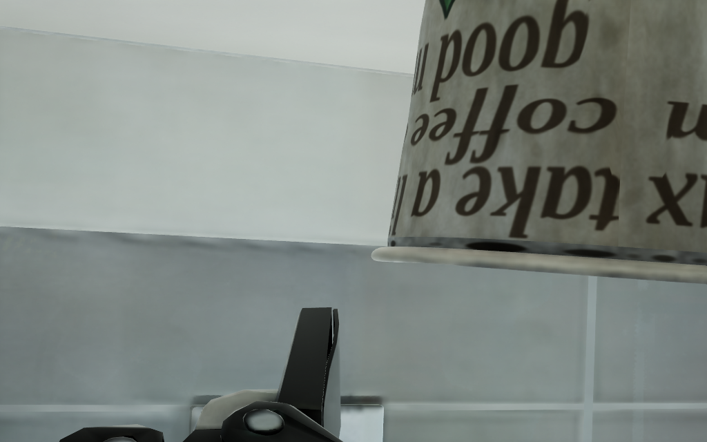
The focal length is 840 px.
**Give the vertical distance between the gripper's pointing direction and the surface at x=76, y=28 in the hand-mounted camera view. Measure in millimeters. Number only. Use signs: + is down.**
-35

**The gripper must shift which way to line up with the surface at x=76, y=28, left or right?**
left

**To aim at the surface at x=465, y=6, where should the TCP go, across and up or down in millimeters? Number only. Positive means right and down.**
-20, -63

